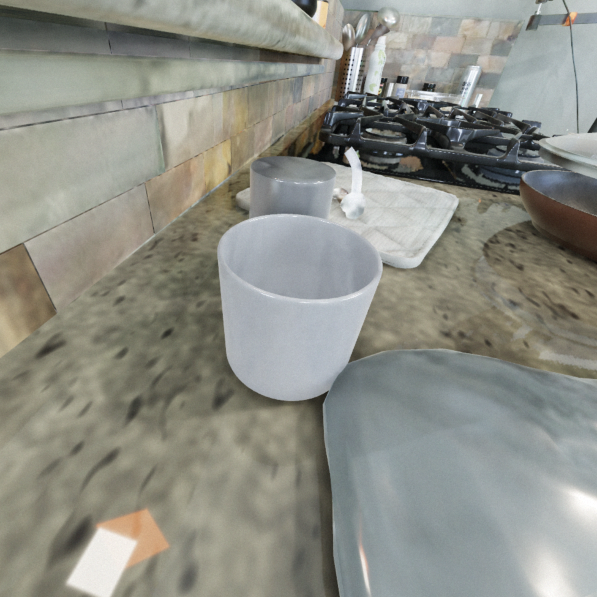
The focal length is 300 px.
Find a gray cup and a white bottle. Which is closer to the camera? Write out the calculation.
Gray cup: at (296, 342), depth ≈ 11.5 cm
White bottle: at (369, 87), depth ≈ 104.3 cm
Compare the depths: 11.5 < 104.3
Closer to the camera: gray cup
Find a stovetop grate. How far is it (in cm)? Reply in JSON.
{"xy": [450, 130], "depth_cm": 49.9}
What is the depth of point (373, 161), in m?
0.49
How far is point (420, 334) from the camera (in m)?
0.19
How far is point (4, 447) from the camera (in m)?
0.12
